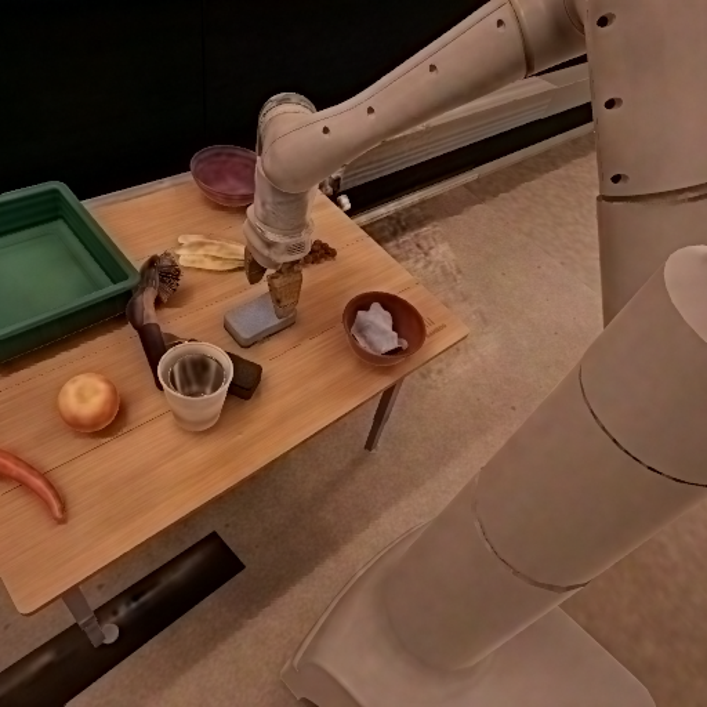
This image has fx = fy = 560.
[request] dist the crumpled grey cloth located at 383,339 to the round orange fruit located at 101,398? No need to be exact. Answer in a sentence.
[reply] The Euclidean distance from the crumpled grey cloth located at 383,339 to the round orange fruit located at 101,398 measures 16 in.
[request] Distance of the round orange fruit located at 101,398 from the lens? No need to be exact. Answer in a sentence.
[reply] Looking through the camera, the round orange fruit located at 101,398 is about 29 in away.
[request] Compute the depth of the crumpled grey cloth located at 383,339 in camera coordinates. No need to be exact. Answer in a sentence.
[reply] The camera sees the crumpled grey cloth located at 383,339 at a depth of 35 in.
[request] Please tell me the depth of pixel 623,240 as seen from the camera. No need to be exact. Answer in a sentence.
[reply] From where the picture was taken, pixel 623,240 is about 21 in away.
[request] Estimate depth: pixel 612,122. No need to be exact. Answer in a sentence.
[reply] The camera sees pixel 612,122 at a depth of 19 in.
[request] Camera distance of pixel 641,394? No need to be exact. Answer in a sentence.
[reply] The distance from the camera to pixel 641,394 comes out to 15 in.
